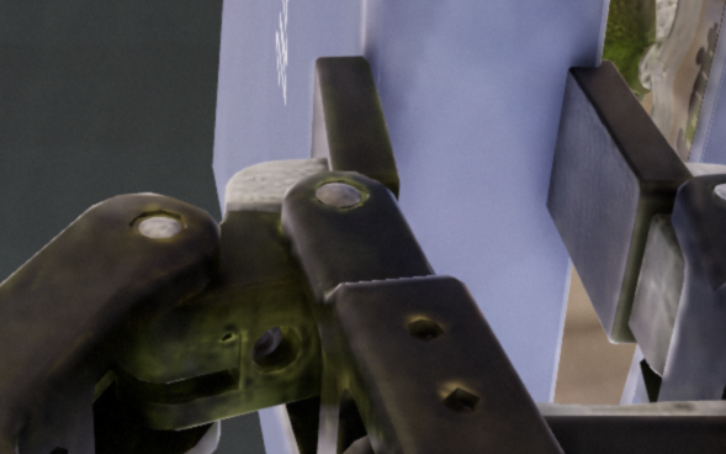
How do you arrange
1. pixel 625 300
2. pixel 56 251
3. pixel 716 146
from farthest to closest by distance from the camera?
pixel 716 146 > pixel 625 300 > pixel 56 251

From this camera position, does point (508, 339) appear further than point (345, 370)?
Yes

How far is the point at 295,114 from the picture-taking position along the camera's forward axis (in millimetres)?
269

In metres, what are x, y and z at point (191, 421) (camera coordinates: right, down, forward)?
(-0.017, 0.020, 0.125)

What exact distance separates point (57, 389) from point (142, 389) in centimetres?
2.6

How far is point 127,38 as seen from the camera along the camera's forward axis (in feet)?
3.483

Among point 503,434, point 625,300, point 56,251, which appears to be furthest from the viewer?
point 625,300

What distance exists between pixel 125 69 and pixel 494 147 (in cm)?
94.3

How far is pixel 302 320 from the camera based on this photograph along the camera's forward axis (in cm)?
12.5

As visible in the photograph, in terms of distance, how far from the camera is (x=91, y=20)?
104.6cm

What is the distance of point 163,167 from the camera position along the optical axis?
1.136m

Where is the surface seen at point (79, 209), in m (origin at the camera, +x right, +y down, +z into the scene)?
(-0.264, -0.017, 1.142)

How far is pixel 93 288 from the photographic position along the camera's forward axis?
10.8cm

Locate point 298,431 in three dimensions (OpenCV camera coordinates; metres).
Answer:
(-0.007, 0.021, 0.128)

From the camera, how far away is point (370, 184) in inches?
5.02

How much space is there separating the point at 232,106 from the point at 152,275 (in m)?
0.303

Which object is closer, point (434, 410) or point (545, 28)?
point (434, 410)

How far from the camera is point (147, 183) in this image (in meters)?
1.142

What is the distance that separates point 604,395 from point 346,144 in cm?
24.9

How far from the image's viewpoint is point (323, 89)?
0.155 m

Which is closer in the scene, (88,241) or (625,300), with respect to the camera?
(88,241)

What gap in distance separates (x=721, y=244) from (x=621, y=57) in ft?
0.750
